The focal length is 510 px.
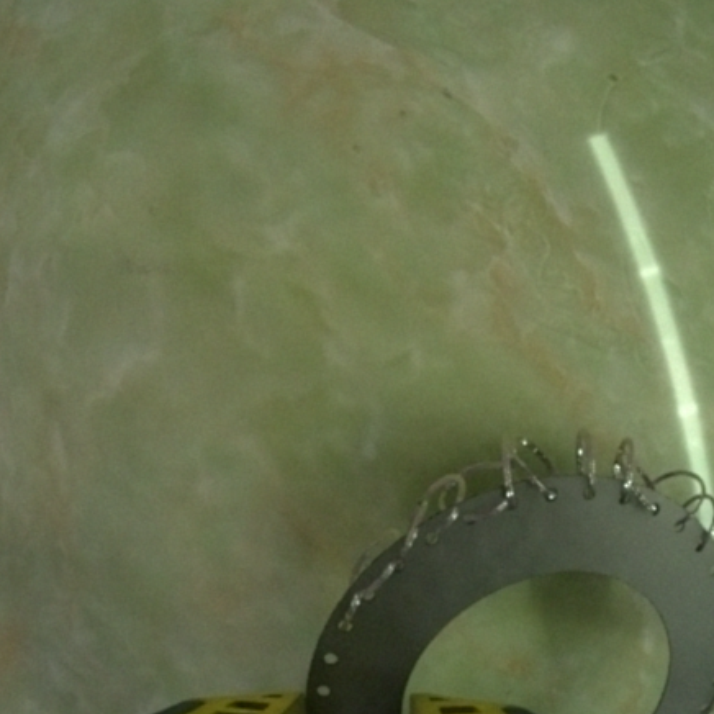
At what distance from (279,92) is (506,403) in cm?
14.5

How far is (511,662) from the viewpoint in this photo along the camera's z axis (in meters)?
0.17

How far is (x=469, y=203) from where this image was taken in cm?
17.3

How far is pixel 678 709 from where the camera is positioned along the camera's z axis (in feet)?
0.38

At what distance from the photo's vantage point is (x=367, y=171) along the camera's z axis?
176 millimetres

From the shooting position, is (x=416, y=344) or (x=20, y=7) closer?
(x=416, y=344)

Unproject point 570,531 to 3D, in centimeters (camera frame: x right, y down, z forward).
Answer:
(5.7, 4.7, 12.4)

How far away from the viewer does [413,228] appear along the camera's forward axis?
0.17m

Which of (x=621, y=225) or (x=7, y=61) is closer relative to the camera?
(x=621, y=225)

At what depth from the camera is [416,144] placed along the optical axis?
17.5cm

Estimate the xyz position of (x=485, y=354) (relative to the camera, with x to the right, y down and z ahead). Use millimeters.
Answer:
(44, -1, 172)

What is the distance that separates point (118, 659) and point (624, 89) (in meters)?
0.33

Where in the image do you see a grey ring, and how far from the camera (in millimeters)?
[500, 537], 124 millimeters

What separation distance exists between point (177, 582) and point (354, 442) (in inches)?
3.63

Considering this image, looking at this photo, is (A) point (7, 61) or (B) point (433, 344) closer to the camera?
(B) point (433, 344)

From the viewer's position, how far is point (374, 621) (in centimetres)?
12.3

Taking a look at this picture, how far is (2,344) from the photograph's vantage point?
0.19 meters

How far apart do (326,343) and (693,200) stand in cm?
15.5
